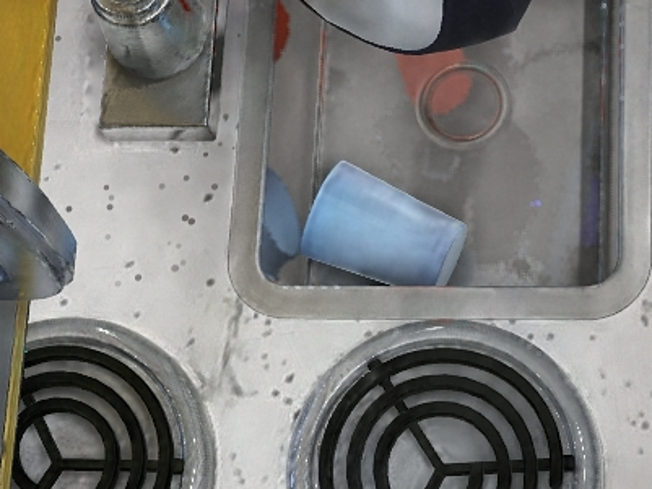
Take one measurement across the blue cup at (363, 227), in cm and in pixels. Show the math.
Actual size ~ 7.2 cm
Opposite edges: (314, 203), (451, 272)
Apparent size = sqrt((451 - 314)**2 + (272 - 203)**2) = 153 px
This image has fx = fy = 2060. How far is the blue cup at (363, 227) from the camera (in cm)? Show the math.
Depth = focal length * actual size / apparent size = 2060 * 7.2 / 153 = 96.9 cm
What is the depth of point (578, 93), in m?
0.989
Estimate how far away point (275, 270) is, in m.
0.937
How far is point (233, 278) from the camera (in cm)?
91.6
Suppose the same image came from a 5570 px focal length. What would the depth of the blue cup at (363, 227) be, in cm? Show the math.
Depth = focal length * actual size / apparent size = 5570 * 7.2 / 153 = 262.1 cm
